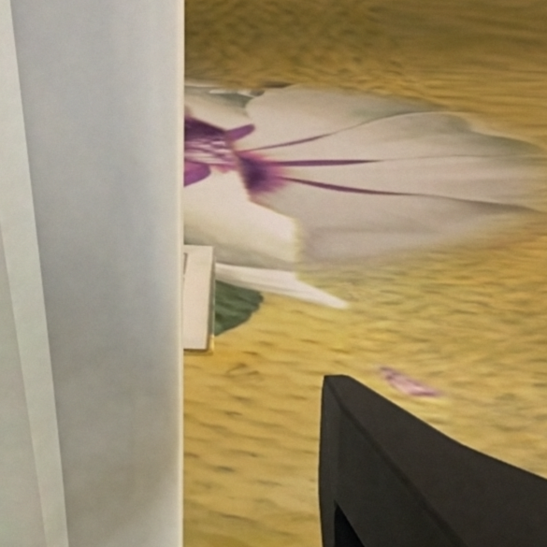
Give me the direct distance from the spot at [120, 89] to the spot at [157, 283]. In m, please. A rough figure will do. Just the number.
0.03
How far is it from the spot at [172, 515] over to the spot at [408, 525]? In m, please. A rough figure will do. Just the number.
0.08
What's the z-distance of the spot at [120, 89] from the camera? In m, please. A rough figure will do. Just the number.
0.11
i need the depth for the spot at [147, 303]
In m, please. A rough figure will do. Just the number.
0.14
